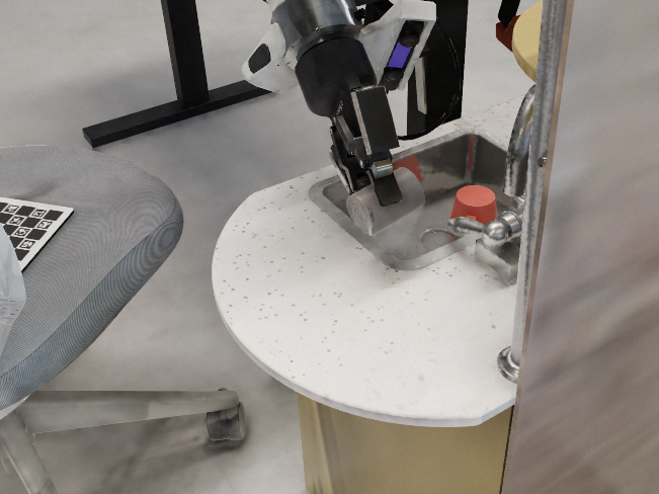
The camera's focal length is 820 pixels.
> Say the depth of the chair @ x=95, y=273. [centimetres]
I'd estimate 97.9 centimetres.
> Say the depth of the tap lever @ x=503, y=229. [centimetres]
I'd estimate 75.6 centimetres.
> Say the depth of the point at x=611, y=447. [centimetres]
I'd estimate 81.6 centimetres.
